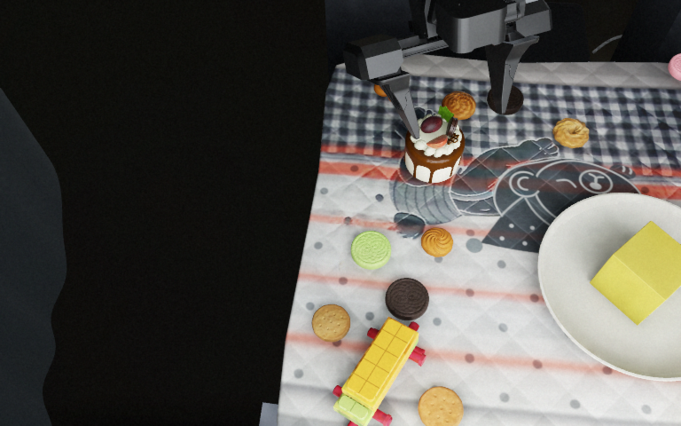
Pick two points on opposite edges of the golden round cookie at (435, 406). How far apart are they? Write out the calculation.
True size: about 4.0 cm
Edges: (417, 406), (462, 406)
Size in the image = 462 - 417 = 45 px
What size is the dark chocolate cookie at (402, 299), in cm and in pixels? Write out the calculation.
True size: about 4.3 cm
Edges: (384, 299), (428, 299)
Size in the image = 428 - 384 = 44 px
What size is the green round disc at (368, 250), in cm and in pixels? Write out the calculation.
True size: about 4.1 cm
Edges: (351, 250), (391, 250)
Size in the image = 391 - 351 = 40 px
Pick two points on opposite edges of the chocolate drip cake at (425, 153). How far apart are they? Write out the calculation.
True size: about 7.4 cm
Edges: (406, 166), (461, 131)
Size in the image = sqrt((461 - 406)^2 + (166 - 131)^2) = 65 px
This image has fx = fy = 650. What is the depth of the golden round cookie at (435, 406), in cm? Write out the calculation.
Depth = focal length * true size / size in the image = 650 * 4.0 / 45 = 57.8 cm
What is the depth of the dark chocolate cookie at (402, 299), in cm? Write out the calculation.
Depth = focal length * true size / size in the image = 650 * 4.3 / 44 = 63.5 cm
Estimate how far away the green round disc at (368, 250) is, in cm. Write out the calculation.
Depth = focal length * true size / size in the image = 650 * 4.1 / 40 = 66.6 cm
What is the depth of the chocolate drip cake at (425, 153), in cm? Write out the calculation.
Depth = focal length * true size / size in the image = 650 * 7.4 / 65 = 74.0 cm
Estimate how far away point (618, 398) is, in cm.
59.0
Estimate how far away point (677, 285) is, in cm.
57.6
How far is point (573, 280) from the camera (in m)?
0.644
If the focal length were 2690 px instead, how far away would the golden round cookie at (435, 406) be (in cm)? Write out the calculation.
Depth = focal length * true size / size in the image = 2690 * 4.0 / 45 = 239.1 cm
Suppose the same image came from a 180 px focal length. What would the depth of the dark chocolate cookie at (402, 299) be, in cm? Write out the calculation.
Depth = focal length * true size / size in the image = 180 * 4.3 / 44 = 17.6 cm
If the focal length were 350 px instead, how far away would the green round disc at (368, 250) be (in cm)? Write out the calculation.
Depth = focal length * true size / size in the image = 350 * 4.1 / 40 = 35.9 cm
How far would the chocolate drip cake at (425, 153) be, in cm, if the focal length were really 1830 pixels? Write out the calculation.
Depth = focal length * true size / size in the image = 1830 * 7.4 / 65 = 208.3 cm
